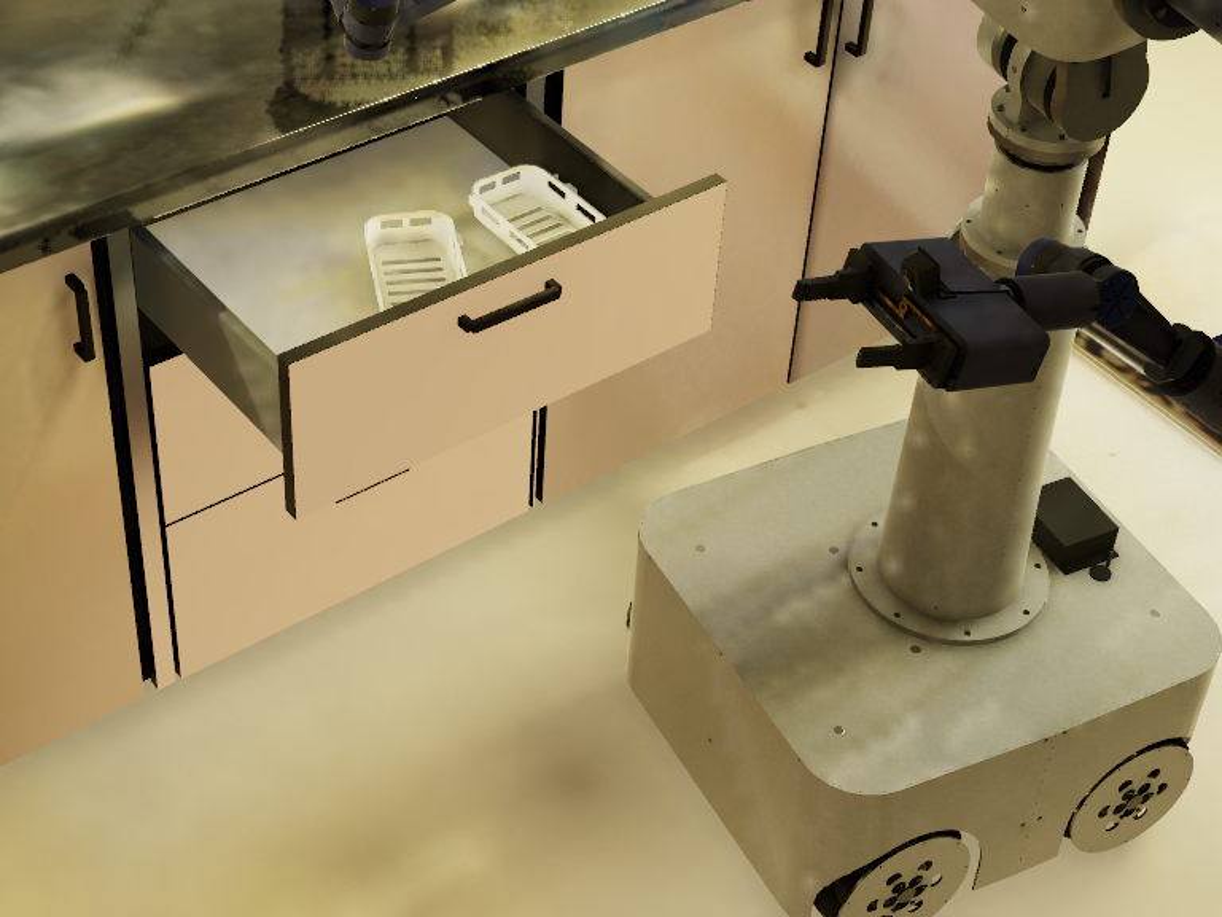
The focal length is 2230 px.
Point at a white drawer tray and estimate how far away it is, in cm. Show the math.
Pixel: (509, 202)
Edges: (482, 224), (573, 186)
Apparent span = √((573 − 482)² + (224 − 186)²) = 99 px
Actual span ≈ 12.0 cm
Distance = focal length × actual span / apparent span = 2230 × 12.0 / 99 = 270.3 cm
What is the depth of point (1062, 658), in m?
2.69
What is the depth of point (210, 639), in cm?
290.6
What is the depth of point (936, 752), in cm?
256.9
